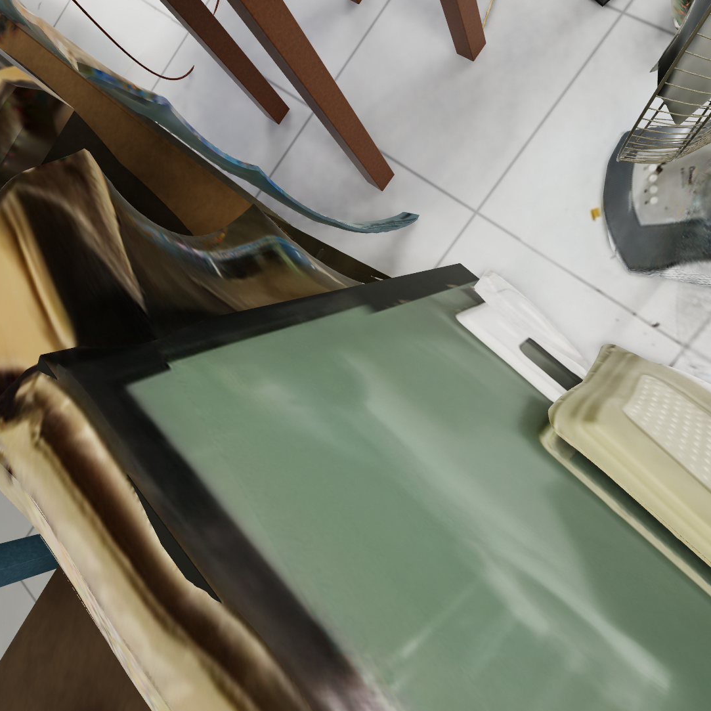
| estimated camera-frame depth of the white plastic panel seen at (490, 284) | 34.6 in |
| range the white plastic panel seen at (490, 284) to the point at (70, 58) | 27.1 in |
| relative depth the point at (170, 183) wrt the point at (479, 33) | -5.5 in |
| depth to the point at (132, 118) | 31.9 in |
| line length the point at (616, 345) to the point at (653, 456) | 11.7 in |
